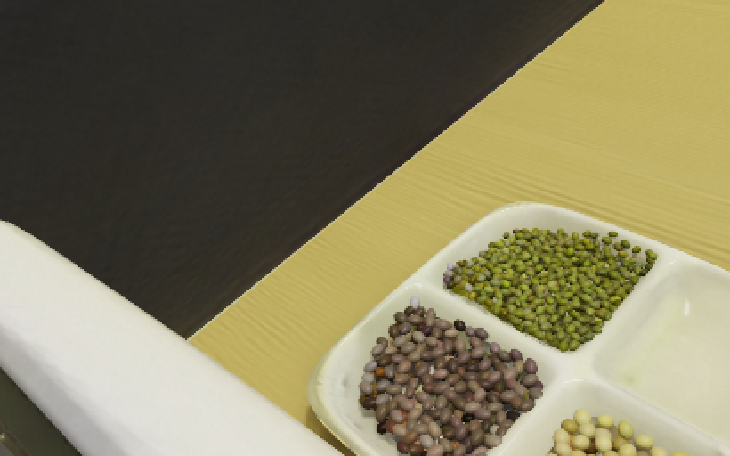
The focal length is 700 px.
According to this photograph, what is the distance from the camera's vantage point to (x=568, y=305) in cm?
30.9

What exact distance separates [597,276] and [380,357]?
107 mm

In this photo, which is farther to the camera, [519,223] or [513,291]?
[519,223]

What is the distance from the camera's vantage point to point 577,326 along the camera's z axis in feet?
0.98

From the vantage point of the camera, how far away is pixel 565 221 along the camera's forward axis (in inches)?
13.80

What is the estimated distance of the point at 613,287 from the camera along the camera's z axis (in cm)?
31.5

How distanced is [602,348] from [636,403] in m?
0.03

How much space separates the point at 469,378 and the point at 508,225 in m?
0.10

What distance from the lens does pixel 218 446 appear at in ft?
0.34

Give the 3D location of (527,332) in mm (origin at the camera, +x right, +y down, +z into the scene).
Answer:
(71, 45, 303)

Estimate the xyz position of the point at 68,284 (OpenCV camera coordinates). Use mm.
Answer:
(-59, 11, 140)

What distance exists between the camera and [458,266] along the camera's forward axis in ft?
1.10

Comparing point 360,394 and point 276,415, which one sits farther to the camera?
point 360,394

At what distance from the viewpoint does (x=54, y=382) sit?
0.397 ft

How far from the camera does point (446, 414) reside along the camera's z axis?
11.08 inches

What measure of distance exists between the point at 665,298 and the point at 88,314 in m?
0.26

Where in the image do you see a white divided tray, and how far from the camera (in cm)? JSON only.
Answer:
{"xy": [709, 344], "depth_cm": 29.4}

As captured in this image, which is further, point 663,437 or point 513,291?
point 513,291
